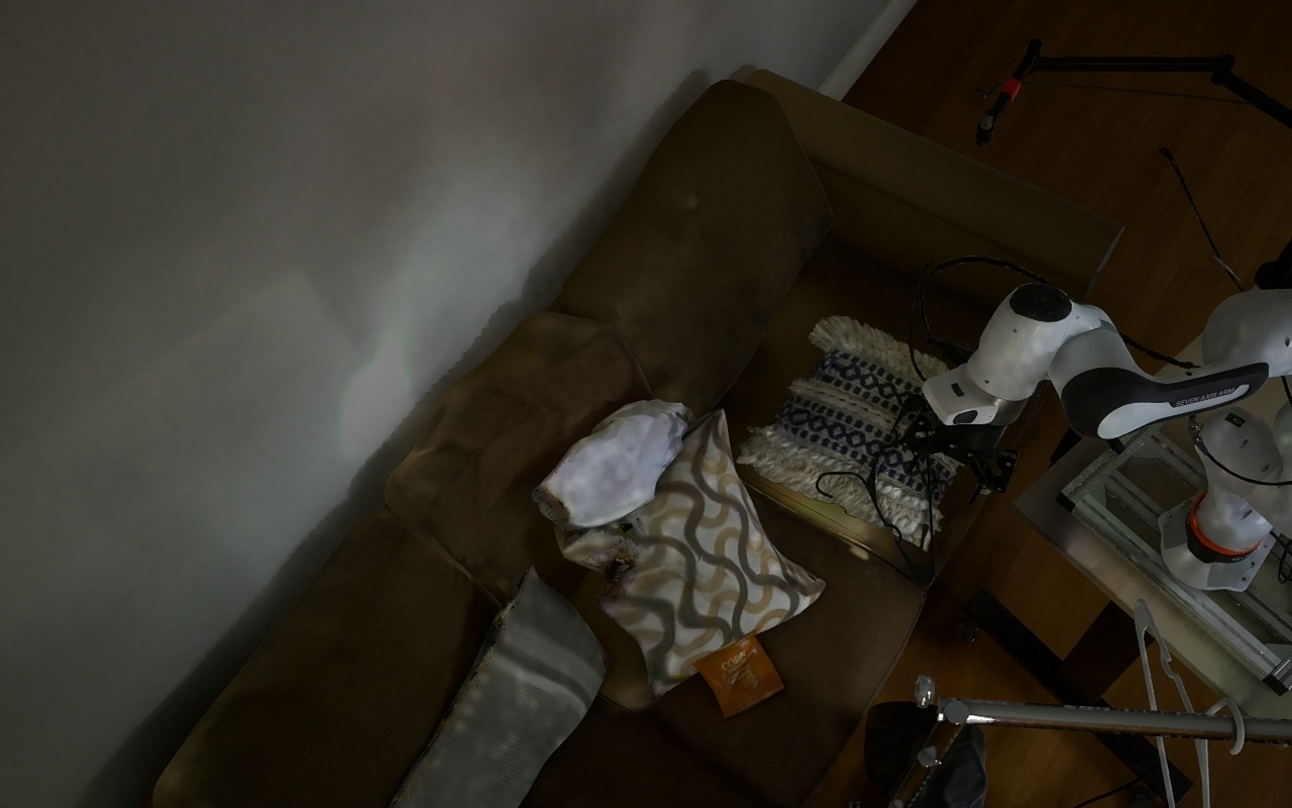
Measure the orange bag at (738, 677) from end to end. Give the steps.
Actual span ≈ 13.3 cm
Edges: (722, 647), (754, 704)
Apparent span = √((754 − 722)² + (704 − 647)²) = 65 px
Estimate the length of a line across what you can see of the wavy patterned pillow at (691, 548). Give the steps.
Actual span ≈ 37.5 cm
Edges: (597, 605), (755, 511)
Apparent span = √((755 − 597)² + (605 − 511)²) = 184 px
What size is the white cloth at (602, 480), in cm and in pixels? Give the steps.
Actual span ≈ 37.6 cm
Edges: (553, 522), (689, 408)
Apparent span = √((689 − 553)² + (522 − 408)²) = 177 px
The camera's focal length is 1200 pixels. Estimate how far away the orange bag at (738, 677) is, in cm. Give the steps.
Distance = focal length × actual span ÷ apparent span = 1200 × 13.3 ÷ 65 = 245.5 cm
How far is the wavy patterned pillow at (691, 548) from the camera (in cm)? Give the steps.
Distance = focal length × actual span ÷ apparent span = 1200 × 37.5 ÷ 184 = 244.6 cm
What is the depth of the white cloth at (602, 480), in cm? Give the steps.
Distance = focal length × actual span ÷ apparent span = 1200 × 37.6 ÷ 177 = 254.9 cm
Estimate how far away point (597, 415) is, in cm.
243.3
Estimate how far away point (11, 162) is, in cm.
136.0
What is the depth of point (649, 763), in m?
2.40
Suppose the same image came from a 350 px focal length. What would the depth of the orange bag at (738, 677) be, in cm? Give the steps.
Distance = focal length × actual span ÷ apparent span = 350 × 13.3 ÷ 65 = 71.6 cm
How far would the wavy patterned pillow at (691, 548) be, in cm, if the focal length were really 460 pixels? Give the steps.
Distance = focal length × actual span ÷ apparent span = 460 × 37.5 ÷ 184 = 93.8 cm
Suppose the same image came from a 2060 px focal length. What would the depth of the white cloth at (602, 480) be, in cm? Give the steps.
Distance = focal length × actual span ÷ apparent span = 2060 × 37.6 ÷ 177 = 437.6 cm
